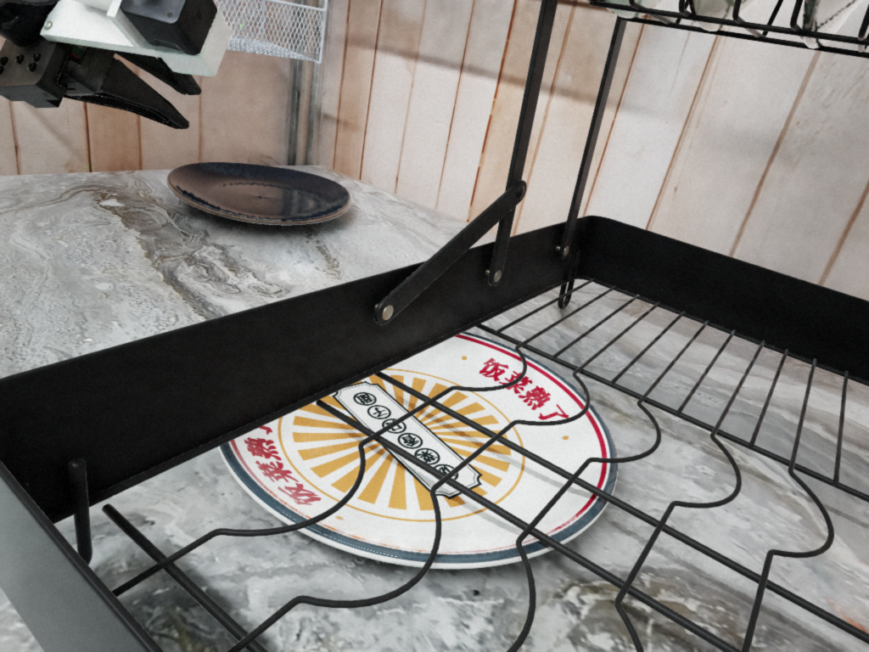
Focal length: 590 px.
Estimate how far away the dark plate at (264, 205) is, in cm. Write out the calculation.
Real size ≈ 16.3 cm
Opposite edges: (166, 182), (350, 205)
Size in the image = √((350 − 166)² + (205 − 182)²) = 185 px
Distance from the camera = focal length × real size / size in the image = 590 × 16.3 / 185 = 52.0 cm
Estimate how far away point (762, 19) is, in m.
0.463
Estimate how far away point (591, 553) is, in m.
0.232
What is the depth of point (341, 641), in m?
0.182
